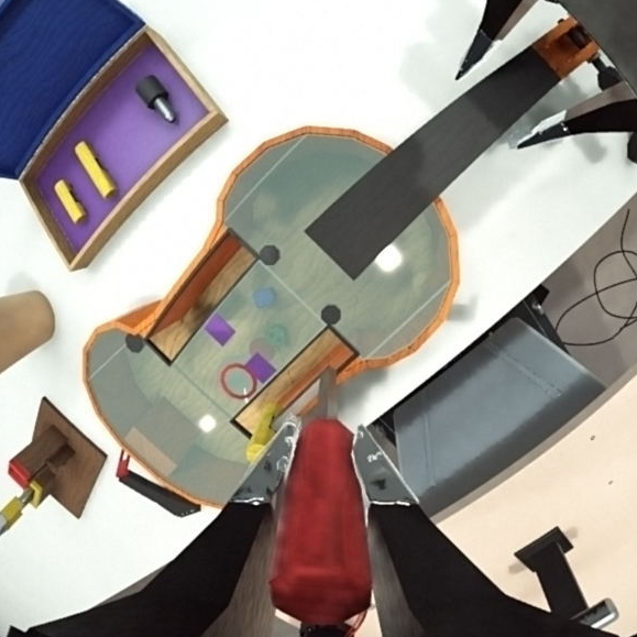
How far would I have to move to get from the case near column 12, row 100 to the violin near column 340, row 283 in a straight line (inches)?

The estimated distance from the violin near column 340, row 283 to the case near column 12, row 100 is 10.7 inches.

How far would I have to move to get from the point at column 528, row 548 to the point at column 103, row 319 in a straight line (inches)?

The estimated distance from the point at column 103, row 319 to the point at column 528, row 548 is 18.9 inches.

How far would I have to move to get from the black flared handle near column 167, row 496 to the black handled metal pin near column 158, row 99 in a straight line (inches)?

The estimated distance from the black handled metal pin near column 158, row 99 to the black flared handle near column 167, row 496 is 12.6 inches.

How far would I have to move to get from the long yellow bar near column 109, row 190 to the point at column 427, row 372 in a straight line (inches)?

The estimated distance from the point at column 427, row 372 to the long yellow bar near column 109, row 190 is 10.5 inches.

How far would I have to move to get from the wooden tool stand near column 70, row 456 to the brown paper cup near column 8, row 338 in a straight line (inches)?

The estimated distance from the brown paper cup near column 8, row 338 to the wooden tool stand near column 70, row 456 is 6.0 inches.

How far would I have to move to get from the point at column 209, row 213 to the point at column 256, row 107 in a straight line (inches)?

The estimated distance from the point at column 256, row 107 to the point at column 209, row 213 is 3.2 inches.

